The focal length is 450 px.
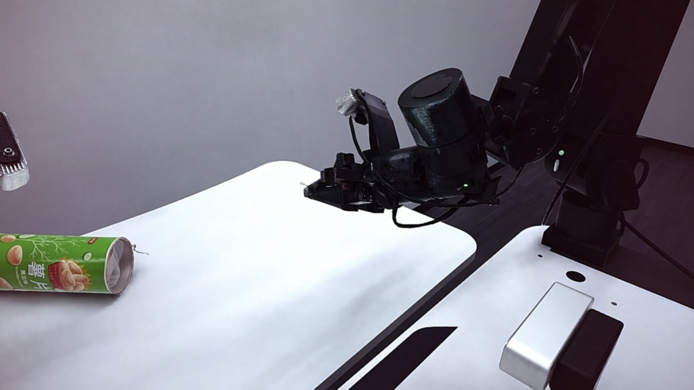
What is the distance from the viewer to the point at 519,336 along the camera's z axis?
0.230m

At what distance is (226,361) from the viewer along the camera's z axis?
462 mm

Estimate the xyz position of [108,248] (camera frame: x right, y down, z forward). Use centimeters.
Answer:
(-27.7, 6.3, 51.8)

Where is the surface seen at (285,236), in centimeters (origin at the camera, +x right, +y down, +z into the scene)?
(-9.3, 6.4, 67.7)

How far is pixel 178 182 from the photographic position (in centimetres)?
112.7

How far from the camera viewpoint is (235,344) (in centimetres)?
48.2

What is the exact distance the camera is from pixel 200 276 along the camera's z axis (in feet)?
1.917

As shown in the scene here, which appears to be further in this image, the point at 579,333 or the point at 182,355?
the point at 182,355

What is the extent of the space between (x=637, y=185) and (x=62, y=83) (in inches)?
38.31

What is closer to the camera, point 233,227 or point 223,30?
point 233,227

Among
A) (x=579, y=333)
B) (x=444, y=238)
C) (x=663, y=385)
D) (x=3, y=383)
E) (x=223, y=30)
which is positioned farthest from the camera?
(x=223, y=30)

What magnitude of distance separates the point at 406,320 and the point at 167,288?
3.442 feet

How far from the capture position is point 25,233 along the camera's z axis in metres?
0.912

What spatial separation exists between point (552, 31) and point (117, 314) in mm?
540

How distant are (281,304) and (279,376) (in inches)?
4.25

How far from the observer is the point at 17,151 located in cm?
36.4

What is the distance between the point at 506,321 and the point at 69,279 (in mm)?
475

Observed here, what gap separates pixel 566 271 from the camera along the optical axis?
47.9 centimetres

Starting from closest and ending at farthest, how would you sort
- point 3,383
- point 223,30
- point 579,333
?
point 579,333 < point 3,383 < point 223,30

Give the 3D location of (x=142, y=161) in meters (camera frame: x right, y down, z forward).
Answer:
(-0.477, -0.078, 1.040)

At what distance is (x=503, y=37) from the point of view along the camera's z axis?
2131 mm

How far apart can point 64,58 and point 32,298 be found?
53.1 cm

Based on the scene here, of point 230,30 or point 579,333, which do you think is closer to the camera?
point 579,333
